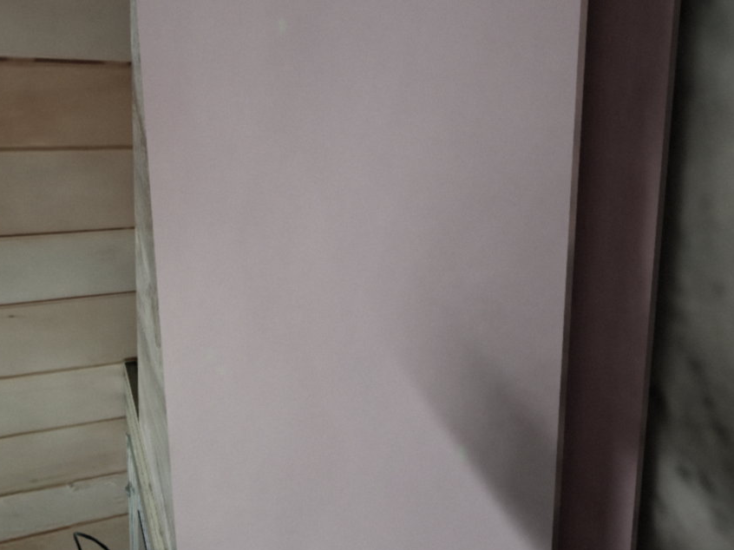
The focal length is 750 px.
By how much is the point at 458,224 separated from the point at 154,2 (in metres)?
0.184

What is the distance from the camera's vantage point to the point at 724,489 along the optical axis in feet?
0.259

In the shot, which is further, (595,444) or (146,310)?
(146,310)

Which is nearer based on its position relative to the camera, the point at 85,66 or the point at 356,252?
the point at 356,252

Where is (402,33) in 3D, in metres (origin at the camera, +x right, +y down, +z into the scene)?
(0.005, -0.033, 0.102)

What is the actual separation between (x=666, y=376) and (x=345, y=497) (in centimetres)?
7.3

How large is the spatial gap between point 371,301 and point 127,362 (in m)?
0.611

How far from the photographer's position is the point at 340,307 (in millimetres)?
131

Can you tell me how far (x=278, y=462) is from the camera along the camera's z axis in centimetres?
17.4

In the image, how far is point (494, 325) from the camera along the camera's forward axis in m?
0.089

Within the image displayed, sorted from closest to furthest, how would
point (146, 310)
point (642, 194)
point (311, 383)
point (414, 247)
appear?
point (642, 194) → point (414, 247) → point (311, 383) → point (146, 310)

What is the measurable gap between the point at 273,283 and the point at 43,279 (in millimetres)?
504

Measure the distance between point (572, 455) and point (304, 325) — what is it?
66 mm

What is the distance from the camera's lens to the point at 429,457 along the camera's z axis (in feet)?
0.353

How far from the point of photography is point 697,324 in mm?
80

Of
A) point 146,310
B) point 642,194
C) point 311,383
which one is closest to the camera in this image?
point 642,194

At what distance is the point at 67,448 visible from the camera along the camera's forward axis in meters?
0.718

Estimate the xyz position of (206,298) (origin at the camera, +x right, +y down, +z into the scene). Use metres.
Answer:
(-0.047, 0.007, 0.220)

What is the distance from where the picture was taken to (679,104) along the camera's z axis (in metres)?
0.079

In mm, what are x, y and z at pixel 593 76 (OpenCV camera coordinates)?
(26, -23, 86)

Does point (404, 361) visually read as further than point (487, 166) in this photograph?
Yes

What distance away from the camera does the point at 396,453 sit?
11.8 centimetres
